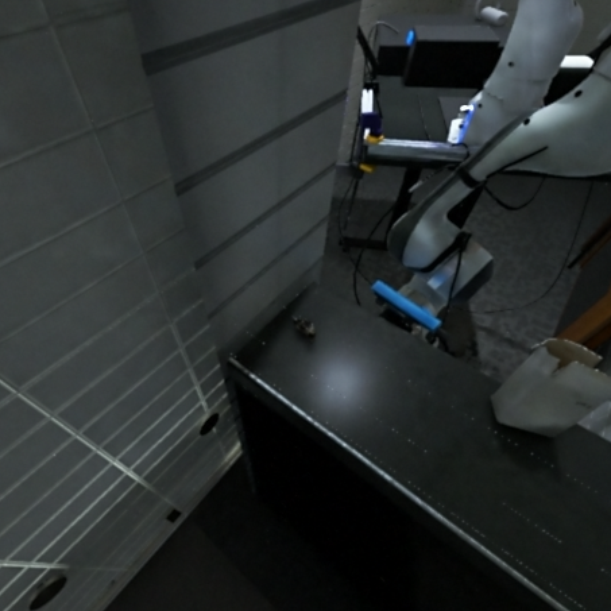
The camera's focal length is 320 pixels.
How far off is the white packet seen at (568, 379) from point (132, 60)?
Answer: 0.541 metres
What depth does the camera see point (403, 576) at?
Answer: 0.546 metres
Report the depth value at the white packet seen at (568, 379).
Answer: 0.365 metres
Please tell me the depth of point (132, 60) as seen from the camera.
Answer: 0.335 metres
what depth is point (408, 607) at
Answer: 0.672 metres
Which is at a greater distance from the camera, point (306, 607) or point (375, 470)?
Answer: point (306, 607)
